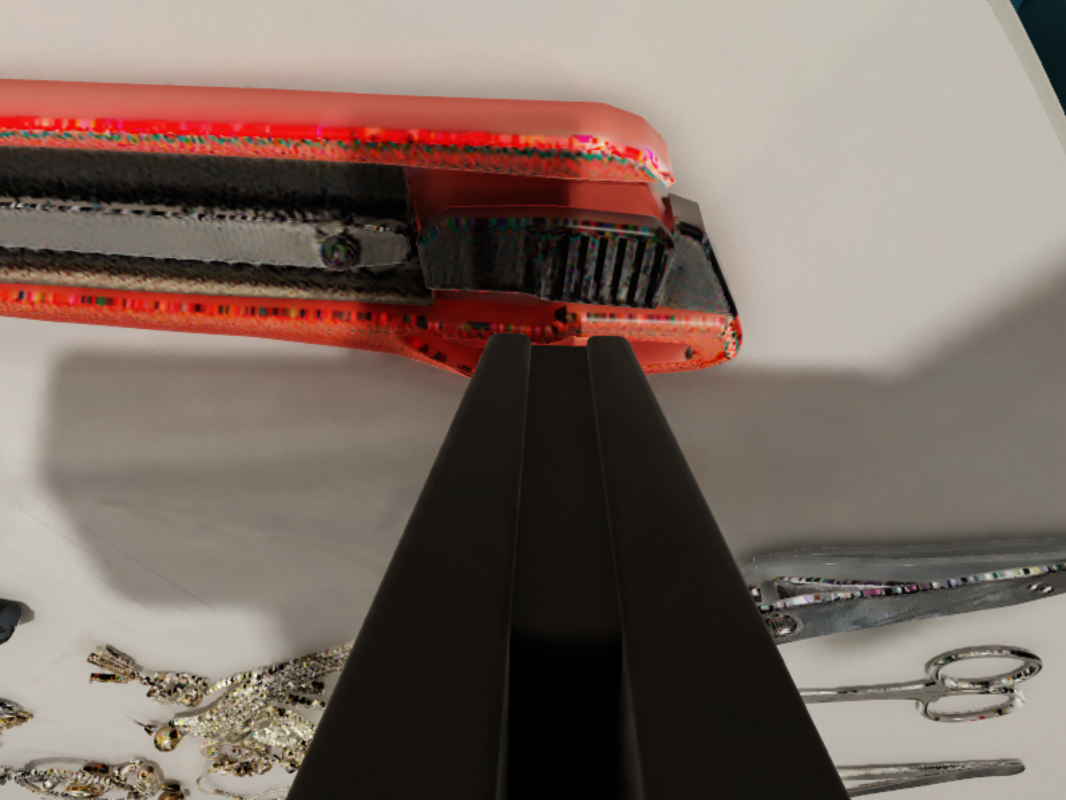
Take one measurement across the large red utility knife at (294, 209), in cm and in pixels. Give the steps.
True size ≈ 3.5 cm
Edge pixels: (289, 340), (299, 89)
Size in pixels = √((299 − 289)² + (340 − 89)²) = 251 px
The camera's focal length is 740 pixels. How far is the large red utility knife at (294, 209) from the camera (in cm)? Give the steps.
Depth = focal length × true size / size in pixels = 740 × 3.5 / 251 = 10.3 cm
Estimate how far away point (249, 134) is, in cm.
8.9
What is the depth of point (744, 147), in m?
0.101
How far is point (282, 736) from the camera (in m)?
0.239
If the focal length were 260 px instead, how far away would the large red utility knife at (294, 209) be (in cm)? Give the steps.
Depth = focal length × true size / size in pixels = 260 × 3.5 / 251 = 3.6 cm
